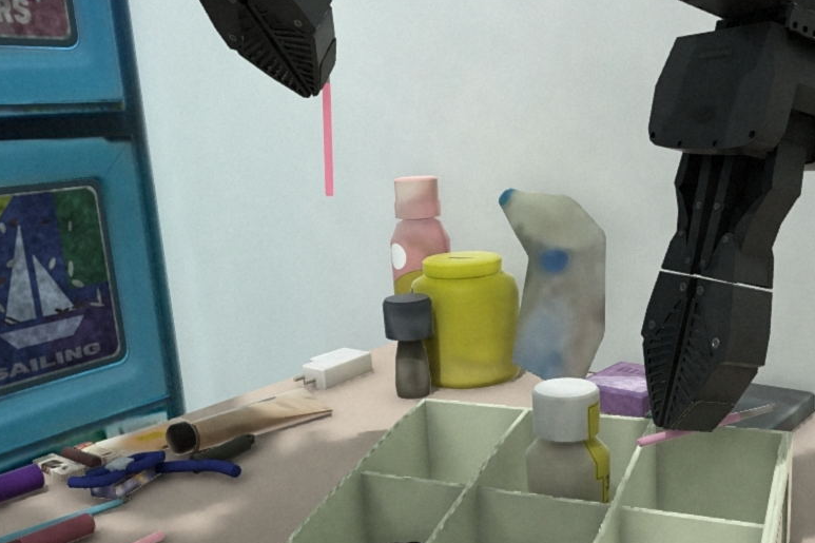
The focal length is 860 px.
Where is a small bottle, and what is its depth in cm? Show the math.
Pixel: (569, 428)
Edge pixels: (533, 440), (602, 440)
Size in pixels = 602 - 533 = 69 px
True size ≈ 3.7 cm
Distance = focal length · true size / size in pixels = 860 · 3.7 / 69 = 46.1 cm
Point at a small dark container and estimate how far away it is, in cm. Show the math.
Pixel: (410, 363)
Edge pixels: (406, 293), (413, 399)
Size in pixels = √((413 - 406)² + (399 - 293)²) = 106 px
True size ≈ 9.2 cm
Distance = focal length · true size / size in pixels = 860 · 9.2 / 106 = 74.6 cm
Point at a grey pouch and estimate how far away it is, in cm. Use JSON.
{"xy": [545, 348], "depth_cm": 73.8}
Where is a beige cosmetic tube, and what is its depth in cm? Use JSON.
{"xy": [305, 409], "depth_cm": 69.8}
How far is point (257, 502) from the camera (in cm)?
55.7
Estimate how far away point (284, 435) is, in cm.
67.4
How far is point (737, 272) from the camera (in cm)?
38.6
